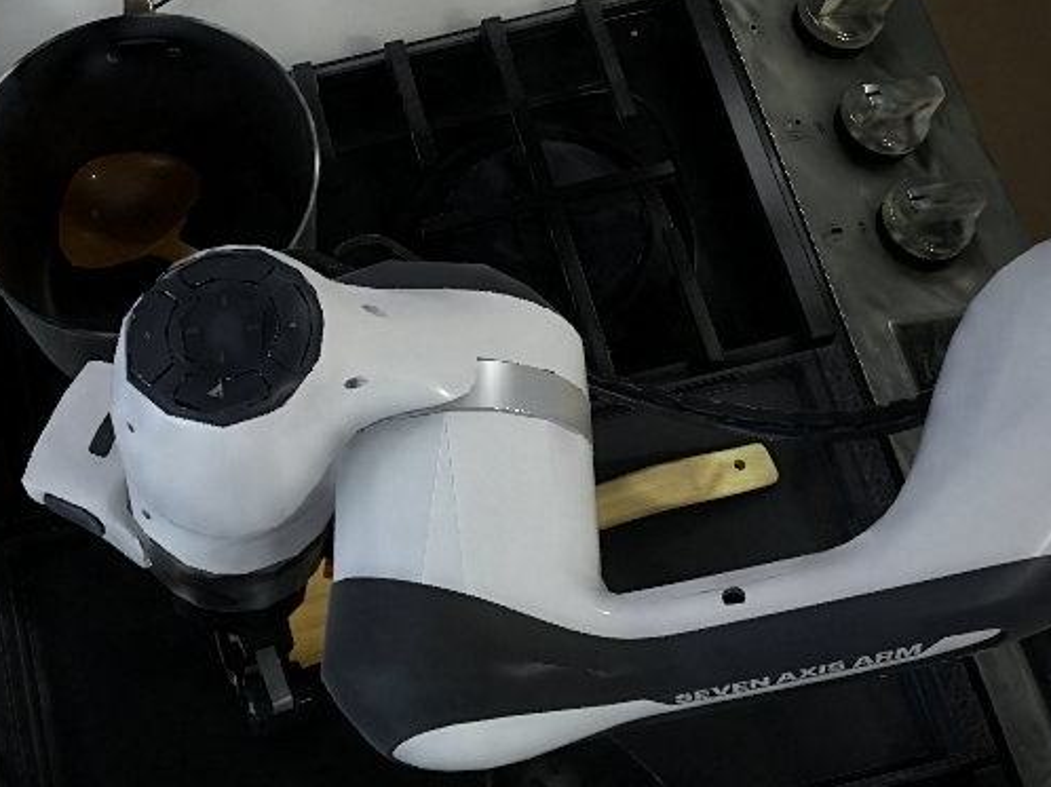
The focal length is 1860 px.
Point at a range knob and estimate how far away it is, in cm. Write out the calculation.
Location: (834, 1)
Edges: (797, 10), (884, 10)
Apparent span = 884 − 797 = 87 px
True span ≈ 5.2 cm
Distance = focal length × true span ÷ apparent span = 1860 × 5.2 ÷ 87 = 111.2 cm
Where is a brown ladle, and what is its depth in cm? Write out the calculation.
Location: (150, 218)
Edges: (61, 210), (193, 210)
Apparent span = 193 − 61 = 132 px
True span ≈ 7.8 cm
Distance = focal length × true span ÷ apparent span = 1860 × 7.8 ÷ 132 = 109.9 cm
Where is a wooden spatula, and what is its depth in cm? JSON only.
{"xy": [674, 477], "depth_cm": 97.4}
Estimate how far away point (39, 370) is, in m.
1.121
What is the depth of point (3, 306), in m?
1.134
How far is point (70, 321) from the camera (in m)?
1.058
